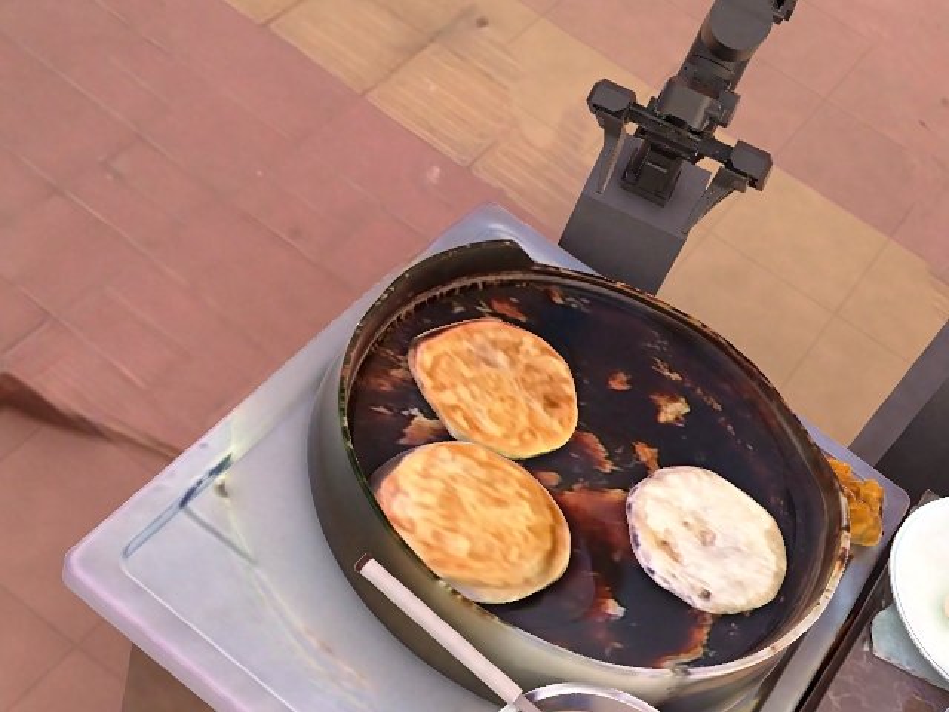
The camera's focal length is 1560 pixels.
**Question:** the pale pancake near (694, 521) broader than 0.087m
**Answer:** yes

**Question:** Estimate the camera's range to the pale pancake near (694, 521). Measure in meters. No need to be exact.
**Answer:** 1.6m

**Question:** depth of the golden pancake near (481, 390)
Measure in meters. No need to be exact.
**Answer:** 1.6m

